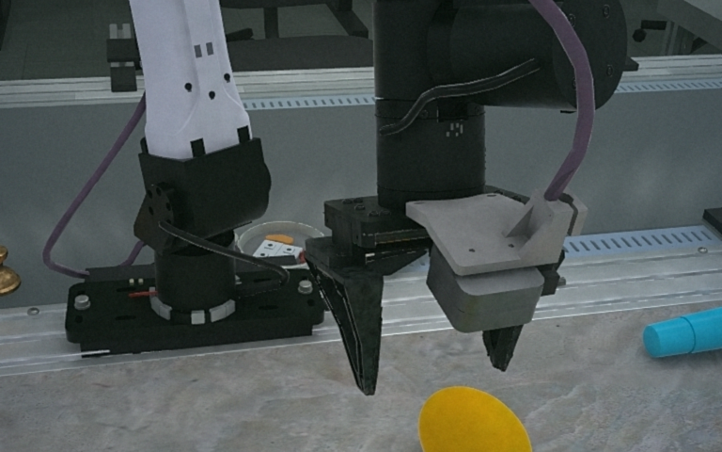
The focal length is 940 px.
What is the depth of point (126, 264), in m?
0.818
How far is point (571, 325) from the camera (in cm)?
77.8
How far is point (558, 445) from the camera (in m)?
0.650
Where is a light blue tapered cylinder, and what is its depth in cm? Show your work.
Position in the image: (674, 334)
Endpoints: (680, 316), (689, 353)
Span in the image = sqrt((689 - 680)^2 + (353 - 316)^2) = 38 px
Real span ≈ 3.0 cm
Depth = focal length * real span / span in the image = 940 * 3.0 / 38 = 74.2 cm
